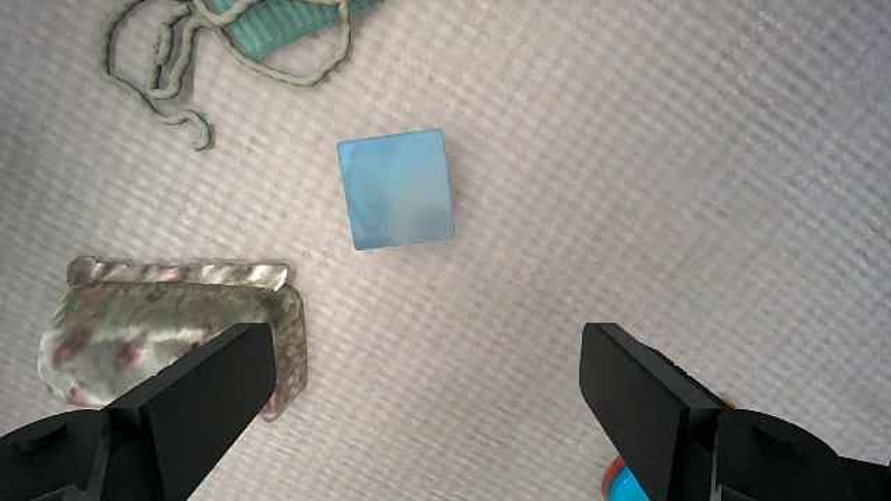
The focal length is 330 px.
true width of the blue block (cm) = 4.9
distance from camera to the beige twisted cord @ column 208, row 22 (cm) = 18.1
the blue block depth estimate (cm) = 15.5
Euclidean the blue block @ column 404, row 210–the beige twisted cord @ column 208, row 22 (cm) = 15.6
